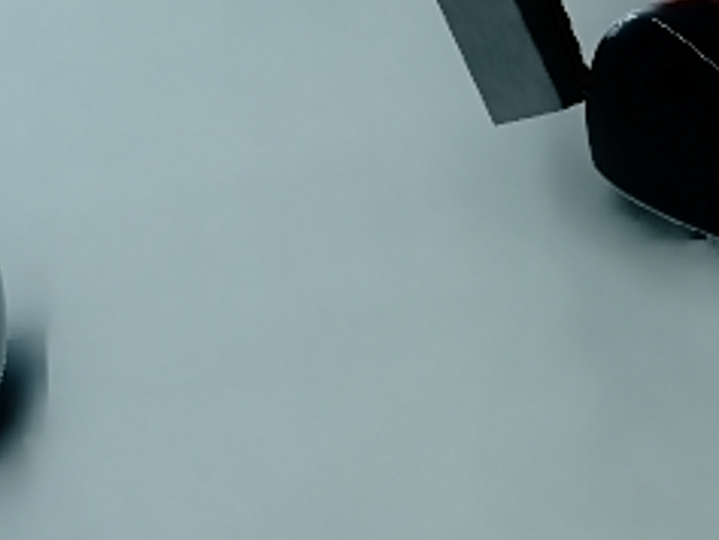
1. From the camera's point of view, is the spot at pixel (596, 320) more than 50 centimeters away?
yes
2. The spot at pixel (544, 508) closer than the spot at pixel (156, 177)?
yes
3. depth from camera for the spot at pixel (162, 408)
78 centimeters, roughly.
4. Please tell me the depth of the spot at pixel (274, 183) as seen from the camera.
84 centimeters or so.
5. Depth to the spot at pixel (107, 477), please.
76 centimeters, roughly.
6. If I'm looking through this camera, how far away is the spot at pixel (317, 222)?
82 centimeters, roughly.
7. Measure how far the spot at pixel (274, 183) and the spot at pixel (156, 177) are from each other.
Approximately 2 centimeters.
